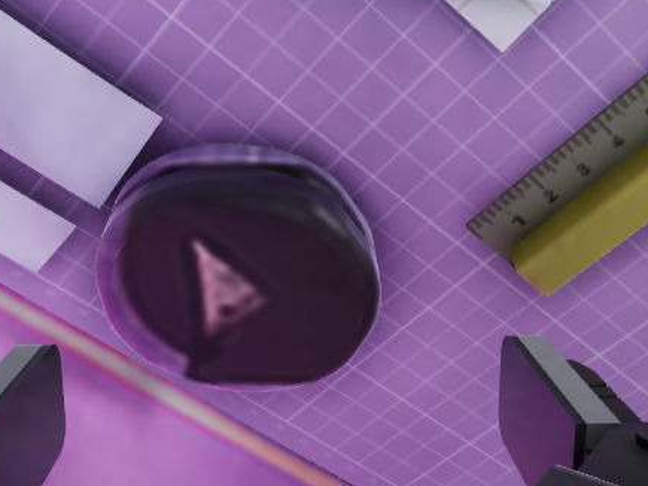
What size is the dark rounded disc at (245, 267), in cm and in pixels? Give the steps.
Physical span ≈ 6.5 cm
Endpoints: (94, 267), (378, 267)
Span in the image = 378 - 94 = 284 px
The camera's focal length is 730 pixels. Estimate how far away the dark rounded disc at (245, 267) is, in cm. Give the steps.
Distance from the camera = focal length · physical span / span in the image = 730 · 6.5 / 284 = 16.7 cm
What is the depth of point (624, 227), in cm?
17.3
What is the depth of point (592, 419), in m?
0.11
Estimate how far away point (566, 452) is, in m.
0.11
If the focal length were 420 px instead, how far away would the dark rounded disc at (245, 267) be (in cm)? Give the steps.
Distance from the camera = focal length · physical span / span in the image = 420 · 6.5 / 284 = 9.6 cm
